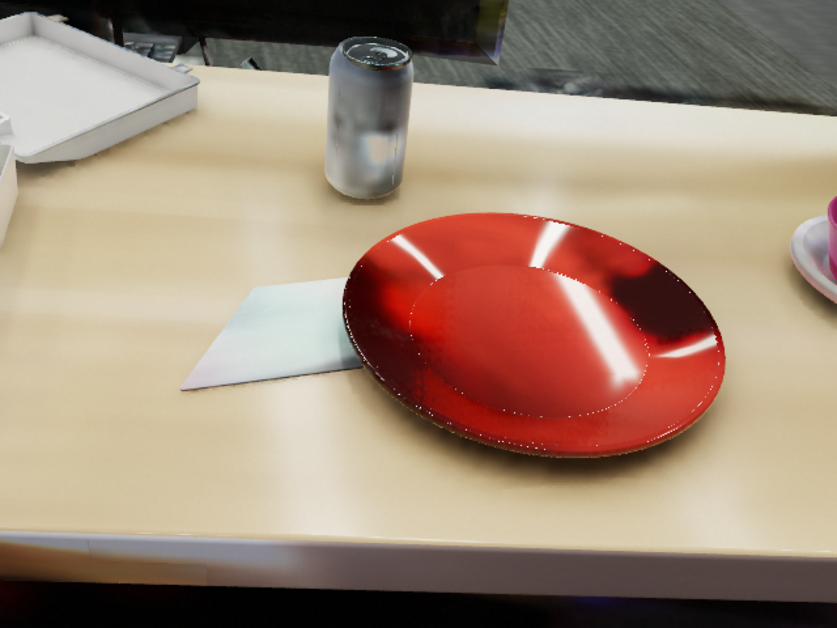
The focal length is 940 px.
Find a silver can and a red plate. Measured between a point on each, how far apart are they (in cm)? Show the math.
Silver can: at (378, 87), depth ≈ 71.1 cm
Red plate: at (485, 325), depth ≈ 65.2 cm
Difference across the image ≈ 19.4 cm
Depth difference = 71.1 − 65.2 = 5.9 cm
Distance = √(difference across the image² + depth difference²) = √(19.4² + 5.9²) = 20.3 cm
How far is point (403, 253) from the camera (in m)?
0.689
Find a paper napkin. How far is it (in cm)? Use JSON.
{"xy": [264, 334], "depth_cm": 62.4}
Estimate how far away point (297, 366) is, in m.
0.602
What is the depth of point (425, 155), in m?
0.852
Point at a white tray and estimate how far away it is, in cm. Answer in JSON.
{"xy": [72, 113], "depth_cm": 84.0}
